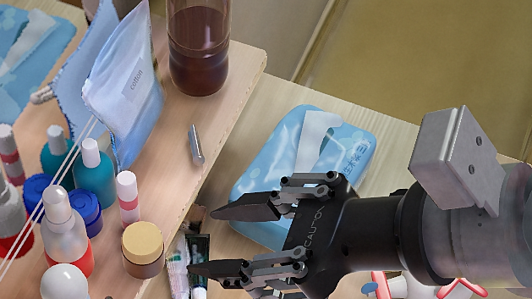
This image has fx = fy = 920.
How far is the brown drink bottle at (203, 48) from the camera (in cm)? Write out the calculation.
Physical size ≈ 5.3 cm
Edge pixels: (169, 48), (228, 48)
Size in pixels = 228 − 169 = 59 px
Depth = focal length × physical size / size in pixels = 920 × 5.3 / 59 = 82.6 cm
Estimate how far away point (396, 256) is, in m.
0.582
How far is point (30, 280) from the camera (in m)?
0.768
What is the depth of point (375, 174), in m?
0.945
